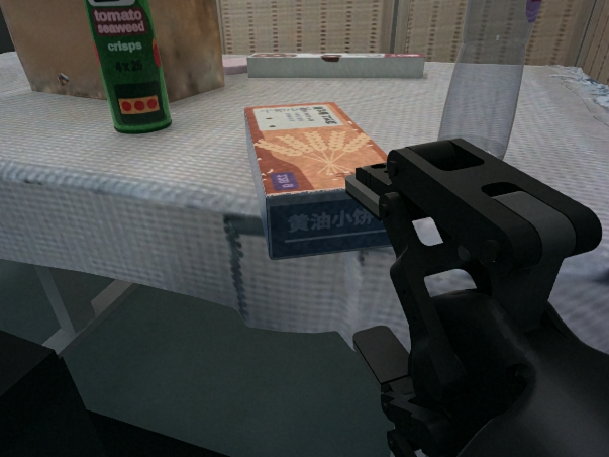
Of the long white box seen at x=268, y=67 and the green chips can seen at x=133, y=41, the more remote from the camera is the long white box.
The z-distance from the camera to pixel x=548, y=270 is 0.097 metres.
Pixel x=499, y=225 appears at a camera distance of 0.091 metres.
